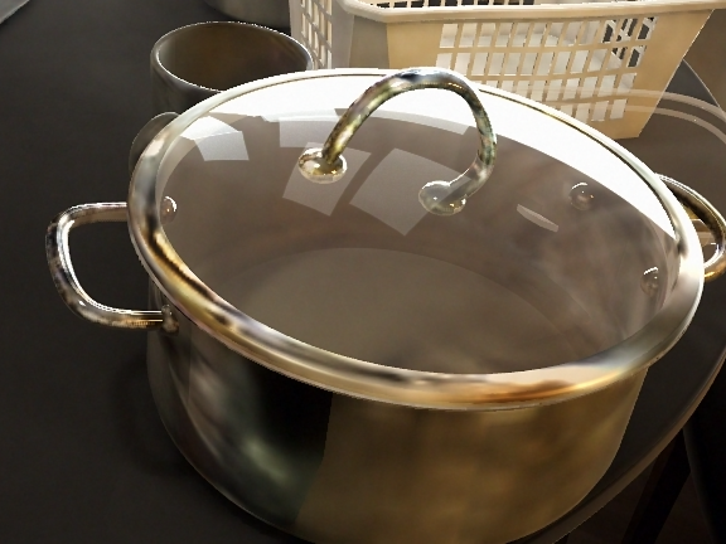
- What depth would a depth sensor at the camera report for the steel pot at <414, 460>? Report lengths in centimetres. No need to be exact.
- 45 cm
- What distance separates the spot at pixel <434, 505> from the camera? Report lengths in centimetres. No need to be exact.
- 46 cm
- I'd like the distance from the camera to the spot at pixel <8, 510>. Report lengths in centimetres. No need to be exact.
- 49 cm
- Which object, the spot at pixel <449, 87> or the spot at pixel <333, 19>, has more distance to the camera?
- The spot at pixel <333, 19>
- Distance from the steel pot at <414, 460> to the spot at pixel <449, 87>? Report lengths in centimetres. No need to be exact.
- 16 cm
